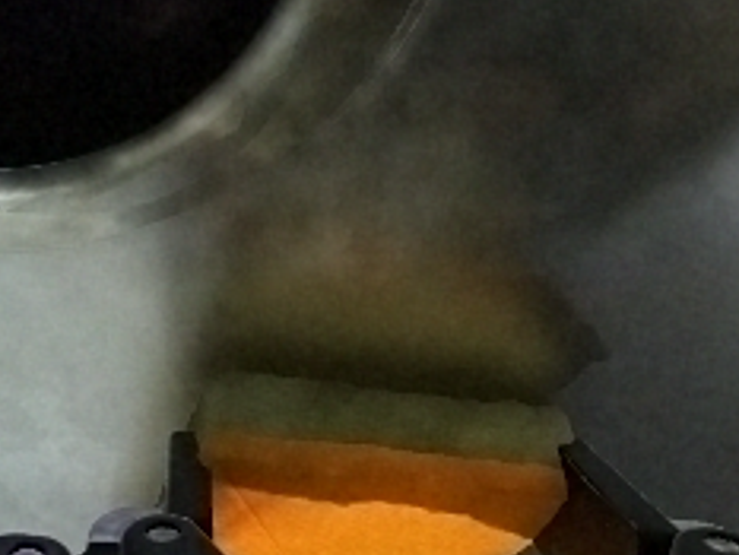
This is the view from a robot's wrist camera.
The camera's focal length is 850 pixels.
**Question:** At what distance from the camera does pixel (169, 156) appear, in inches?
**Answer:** roughly 4.5 in

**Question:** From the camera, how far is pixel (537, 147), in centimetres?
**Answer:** roughly 12.3 cm

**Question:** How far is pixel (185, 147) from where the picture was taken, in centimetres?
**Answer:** roughly 11.5 cm

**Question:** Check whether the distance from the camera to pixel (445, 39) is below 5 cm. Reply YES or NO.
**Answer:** NO

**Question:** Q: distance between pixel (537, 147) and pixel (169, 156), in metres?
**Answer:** roughly 0.049 m

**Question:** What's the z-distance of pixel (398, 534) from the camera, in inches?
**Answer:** roughly 6.6 in

